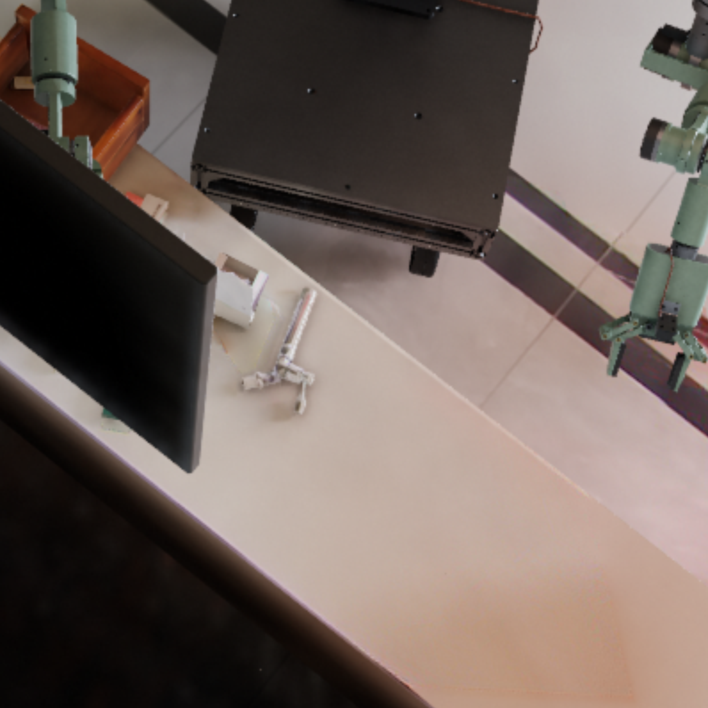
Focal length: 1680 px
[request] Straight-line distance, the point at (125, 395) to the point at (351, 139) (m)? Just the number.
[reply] 0.92
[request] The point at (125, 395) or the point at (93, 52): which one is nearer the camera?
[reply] point at (125, 395)
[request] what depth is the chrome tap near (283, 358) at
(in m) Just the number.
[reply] 2.67
